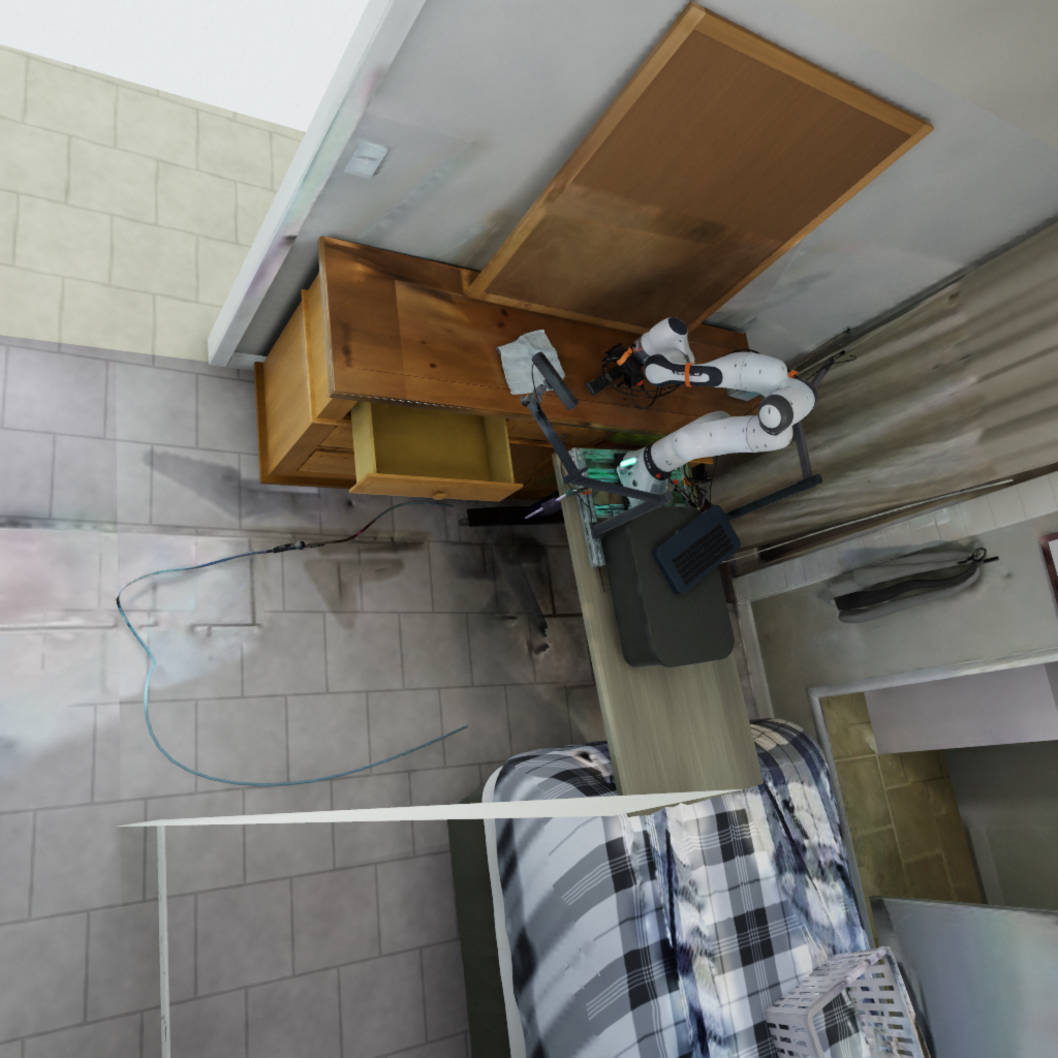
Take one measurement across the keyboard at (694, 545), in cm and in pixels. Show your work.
Physical span ≈ 17.5 cm
Opposite edges: (681, 528), (712, 570)
Span in pixels = √((712 − 681)² + (570 − 528)²) = 52 px
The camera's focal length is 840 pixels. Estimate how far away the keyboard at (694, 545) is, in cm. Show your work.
Distance from the camera = focal length × physical span / span in pixels = 840 × 17.5 / 52 = 282.7 cm
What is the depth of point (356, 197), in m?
2.308
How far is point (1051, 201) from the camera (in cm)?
280.2
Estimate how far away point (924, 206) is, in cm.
272.3
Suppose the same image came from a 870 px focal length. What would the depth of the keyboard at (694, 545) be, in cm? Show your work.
Distance from the camera = focal length × physical span / span in pixels = 870 × 17.5 / 52 = 292.8 cm
